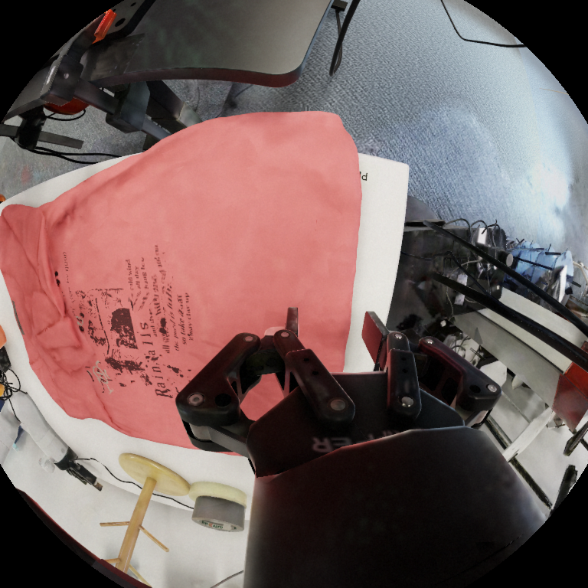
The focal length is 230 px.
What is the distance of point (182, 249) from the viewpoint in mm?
180

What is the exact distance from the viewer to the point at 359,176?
166mm

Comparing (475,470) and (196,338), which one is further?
(196,338)

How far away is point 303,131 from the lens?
6.07 inches

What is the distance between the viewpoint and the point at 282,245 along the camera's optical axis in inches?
7.19

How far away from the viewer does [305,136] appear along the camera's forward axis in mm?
155

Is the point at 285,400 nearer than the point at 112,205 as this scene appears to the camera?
Yes

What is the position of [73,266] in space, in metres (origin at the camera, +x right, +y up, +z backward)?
(-0.246, 0.030, -0.176)

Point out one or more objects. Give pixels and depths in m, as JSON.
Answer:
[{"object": "grey duct tape roll", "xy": [206, 506], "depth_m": 0.277}, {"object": "pale yellow tape roll", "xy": [217, 488], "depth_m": 0.302}, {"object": "wooden mug tree", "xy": [167, 479], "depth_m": 0.300}]

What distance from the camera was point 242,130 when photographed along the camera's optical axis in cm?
15.0

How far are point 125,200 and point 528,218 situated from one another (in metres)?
1.805

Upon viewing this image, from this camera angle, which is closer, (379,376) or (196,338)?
(379,376)

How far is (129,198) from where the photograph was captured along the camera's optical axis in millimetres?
161

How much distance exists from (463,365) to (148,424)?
368 mm

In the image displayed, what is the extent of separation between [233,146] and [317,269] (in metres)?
0.121

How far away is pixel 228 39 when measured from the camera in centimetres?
8.9

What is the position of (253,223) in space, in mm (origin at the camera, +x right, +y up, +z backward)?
(-31, 55, -176)

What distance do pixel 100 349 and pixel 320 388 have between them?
0.924 feet
